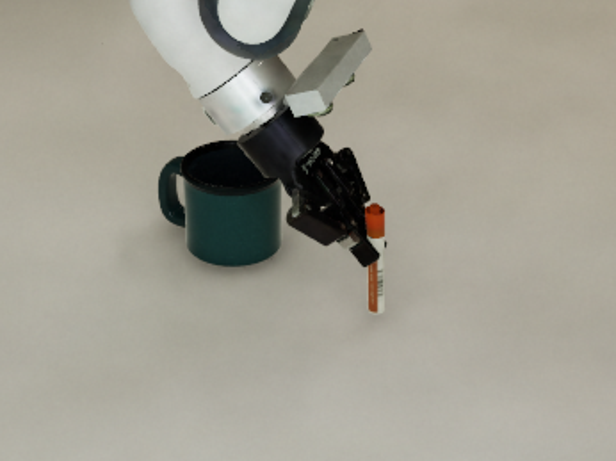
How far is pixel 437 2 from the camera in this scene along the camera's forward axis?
4.696 metres

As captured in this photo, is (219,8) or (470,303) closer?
(219,8)

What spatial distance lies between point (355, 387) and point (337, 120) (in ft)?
1.799

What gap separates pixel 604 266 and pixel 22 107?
70.7 cm

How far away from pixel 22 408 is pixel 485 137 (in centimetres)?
71.3

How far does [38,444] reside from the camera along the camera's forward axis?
388.9 cm

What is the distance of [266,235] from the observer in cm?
416.9

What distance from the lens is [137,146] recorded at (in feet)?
14.438

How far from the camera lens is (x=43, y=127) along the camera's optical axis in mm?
4441

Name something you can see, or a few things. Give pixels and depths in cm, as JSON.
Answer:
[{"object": "marker", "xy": [376, 291], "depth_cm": 405.2}, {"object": "dark teal mug", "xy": [230, 235], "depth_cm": 415.3}]

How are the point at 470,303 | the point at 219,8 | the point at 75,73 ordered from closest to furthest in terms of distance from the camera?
the point at 219,8
the point at 470,303
the point at 75,73

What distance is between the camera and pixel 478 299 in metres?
4.116

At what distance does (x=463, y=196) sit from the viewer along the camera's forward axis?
14.108 feet

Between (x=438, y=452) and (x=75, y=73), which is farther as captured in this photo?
(x=75, y=73)

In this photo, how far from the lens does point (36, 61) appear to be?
4.576 metres

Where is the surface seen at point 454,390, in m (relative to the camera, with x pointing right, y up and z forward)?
(0.142, -0.155, 3.967)

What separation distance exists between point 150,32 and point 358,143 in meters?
0.496

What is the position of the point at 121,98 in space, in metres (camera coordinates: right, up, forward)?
(-0.204, 0.144, 4.497)
